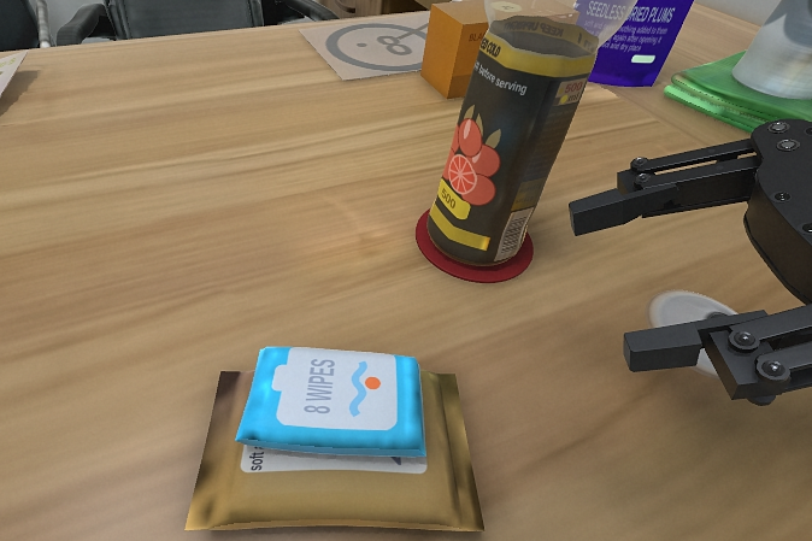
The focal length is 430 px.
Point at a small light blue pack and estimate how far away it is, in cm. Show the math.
Pixel: (380, 410)
Edge pixels: (249, 395), (422, 409)
Size in the image = sqrt((422 - 249)^2 + (409 - 395)^2) = 174 px
True size ≈ 7.7 cm
Distance from the camera = focal length * true size / size in the image = 430 * 7.7 / 174 = 19.0 cm
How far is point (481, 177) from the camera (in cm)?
26.4
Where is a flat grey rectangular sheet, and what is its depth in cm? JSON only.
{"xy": [396, 46], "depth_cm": 59.0}
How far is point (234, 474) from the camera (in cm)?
18.7
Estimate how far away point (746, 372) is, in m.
0.124
